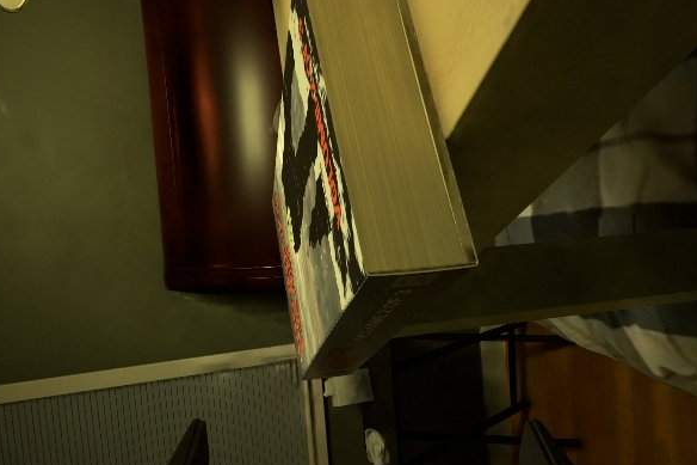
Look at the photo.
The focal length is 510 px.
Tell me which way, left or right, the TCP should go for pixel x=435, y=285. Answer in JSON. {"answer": "right"}
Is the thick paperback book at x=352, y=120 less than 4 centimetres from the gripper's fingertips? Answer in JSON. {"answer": false}
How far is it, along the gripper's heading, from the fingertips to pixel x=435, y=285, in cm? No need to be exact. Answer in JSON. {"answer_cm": 3}
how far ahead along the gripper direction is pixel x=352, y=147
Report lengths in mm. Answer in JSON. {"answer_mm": 40}
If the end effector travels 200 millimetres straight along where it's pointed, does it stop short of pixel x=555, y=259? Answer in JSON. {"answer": true}
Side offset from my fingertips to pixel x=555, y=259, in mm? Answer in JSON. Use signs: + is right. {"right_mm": 161}
